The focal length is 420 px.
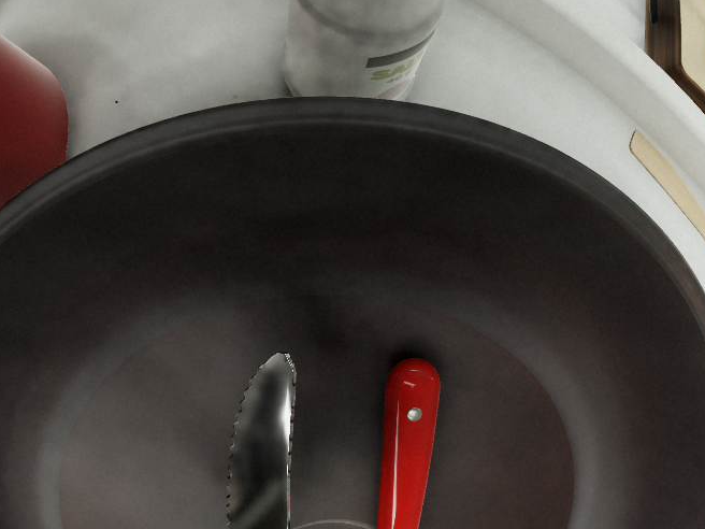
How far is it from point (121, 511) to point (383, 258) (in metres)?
0.138

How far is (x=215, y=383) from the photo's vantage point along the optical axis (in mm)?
128

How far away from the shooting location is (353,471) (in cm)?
13.4

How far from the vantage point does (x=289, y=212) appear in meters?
0.111

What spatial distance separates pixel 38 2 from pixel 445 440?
0.240 metres

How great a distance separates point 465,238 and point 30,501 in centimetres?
19.5

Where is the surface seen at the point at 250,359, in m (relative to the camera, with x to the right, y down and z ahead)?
(-0.032, 0.031, 0.129)

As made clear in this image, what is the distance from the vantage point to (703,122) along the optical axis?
0.126m

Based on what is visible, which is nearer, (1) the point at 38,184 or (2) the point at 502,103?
(1) the point at 38,184

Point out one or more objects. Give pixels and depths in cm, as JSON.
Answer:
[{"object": "red handled utensil", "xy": [403, 402], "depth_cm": 12.4}, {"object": "table knife", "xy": [259, 515], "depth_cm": 8.2}]

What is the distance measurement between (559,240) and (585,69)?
8.5 cm

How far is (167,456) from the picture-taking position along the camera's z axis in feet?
0.416

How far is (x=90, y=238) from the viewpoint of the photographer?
8.9cm

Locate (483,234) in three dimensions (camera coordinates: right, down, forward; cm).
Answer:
(3.7, -0.8, 11.6)

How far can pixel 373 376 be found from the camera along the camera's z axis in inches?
5.27

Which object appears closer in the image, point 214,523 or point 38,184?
point 38,184

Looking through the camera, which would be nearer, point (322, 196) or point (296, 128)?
point (296, 128)

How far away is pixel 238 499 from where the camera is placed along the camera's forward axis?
0.083 metres
